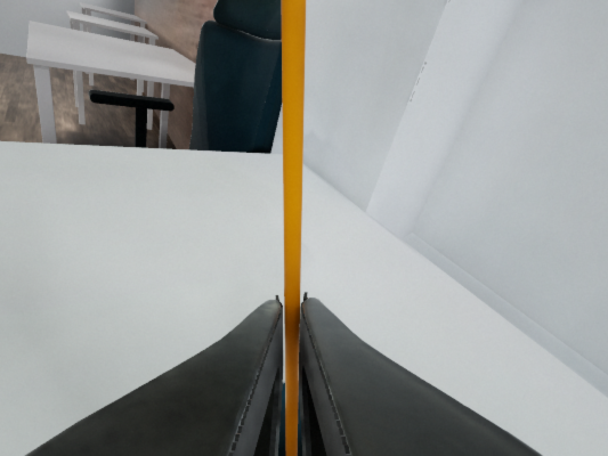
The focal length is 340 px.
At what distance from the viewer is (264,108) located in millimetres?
926

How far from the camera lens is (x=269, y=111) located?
0.916 metres

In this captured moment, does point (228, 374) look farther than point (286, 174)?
No

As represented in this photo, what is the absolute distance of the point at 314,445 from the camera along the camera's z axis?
6.7 centimetres

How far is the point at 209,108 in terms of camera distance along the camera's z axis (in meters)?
1.121

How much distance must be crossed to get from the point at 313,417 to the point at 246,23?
1.234 m

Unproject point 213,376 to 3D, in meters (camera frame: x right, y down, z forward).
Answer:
(-0.011, 0.018, 0.042)

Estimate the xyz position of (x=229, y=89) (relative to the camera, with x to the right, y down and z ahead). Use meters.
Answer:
(-0.234, -0.435, 1.056)

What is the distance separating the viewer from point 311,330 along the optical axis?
61 mm

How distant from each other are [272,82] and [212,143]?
13.46 inches

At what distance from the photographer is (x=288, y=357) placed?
9.6 centimetres

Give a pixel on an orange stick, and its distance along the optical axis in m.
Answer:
(291, 224), 0.074 m

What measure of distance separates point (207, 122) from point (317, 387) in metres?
1.206

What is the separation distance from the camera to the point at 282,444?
7.03 inches

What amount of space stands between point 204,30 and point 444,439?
4.493ft

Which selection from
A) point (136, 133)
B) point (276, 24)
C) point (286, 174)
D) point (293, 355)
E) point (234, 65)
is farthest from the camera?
point (136, 133)

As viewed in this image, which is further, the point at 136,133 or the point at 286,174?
the point at 136,133

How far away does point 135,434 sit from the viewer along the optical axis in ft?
0.096
